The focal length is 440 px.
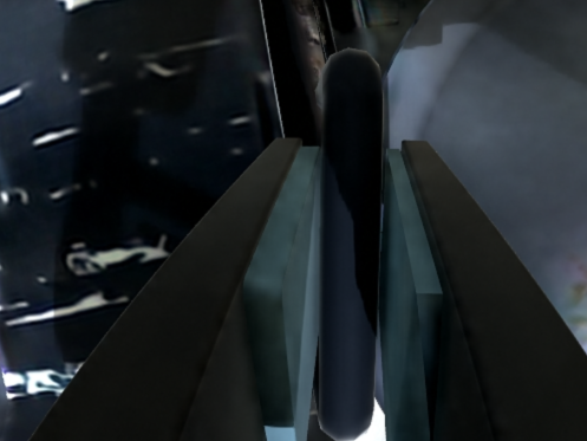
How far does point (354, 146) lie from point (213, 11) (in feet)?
0.562

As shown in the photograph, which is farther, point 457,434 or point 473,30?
point 473,30

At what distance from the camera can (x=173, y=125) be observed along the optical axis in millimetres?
205

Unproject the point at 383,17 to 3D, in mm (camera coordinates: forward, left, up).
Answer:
(262, -56, 134)

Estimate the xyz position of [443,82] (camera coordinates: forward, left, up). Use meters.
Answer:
(0.089, -0.032, 0.031)

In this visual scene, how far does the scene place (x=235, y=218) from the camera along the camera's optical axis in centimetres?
4.1

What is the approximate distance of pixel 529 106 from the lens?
0.076 metres

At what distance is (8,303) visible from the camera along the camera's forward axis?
0.710 ft

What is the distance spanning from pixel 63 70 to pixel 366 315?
0.209 meters

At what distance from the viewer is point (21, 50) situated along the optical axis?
0.637 feet

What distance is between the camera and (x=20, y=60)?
0.640ft

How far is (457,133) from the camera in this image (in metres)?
0.085

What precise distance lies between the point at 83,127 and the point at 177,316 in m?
0.209

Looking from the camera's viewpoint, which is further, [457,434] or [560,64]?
[560,64]

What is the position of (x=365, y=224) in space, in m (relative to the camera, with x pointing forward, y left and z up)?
(0.061, -0.010, 0.000)

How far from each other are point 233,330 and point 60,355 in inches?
9.59

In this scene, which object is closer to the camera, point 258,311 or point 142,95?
point 258,311

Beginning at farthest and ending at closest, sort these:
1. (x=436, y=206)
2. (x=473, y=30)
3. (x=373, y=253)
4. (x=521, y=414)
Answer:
(x=473, y=30) → (x=373, y=253) → (x=436, y=206) → (x=521, y=414)

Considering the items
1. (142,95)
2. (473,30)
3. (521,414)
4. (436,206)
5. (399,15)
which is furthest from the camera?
(399,15)

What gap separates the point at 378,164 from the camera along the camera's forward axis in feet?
0.202

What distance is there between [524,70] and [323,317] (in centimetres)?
6.5

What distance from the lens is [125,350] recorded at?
2.5 centimetres
